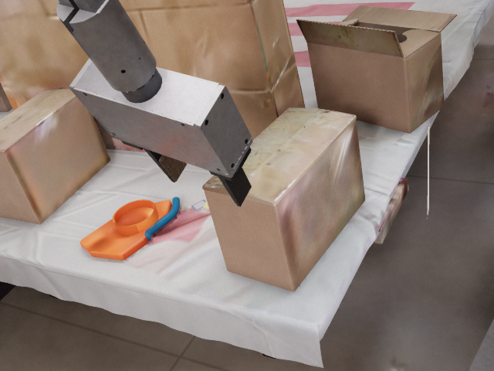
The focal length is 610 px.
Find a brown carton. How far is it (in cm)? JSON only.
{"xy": [284, 169], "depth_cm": 76.0}
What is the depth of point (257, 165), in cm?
77.6
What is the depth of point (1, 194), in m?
1.07
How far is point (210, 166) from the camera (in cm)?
55.2
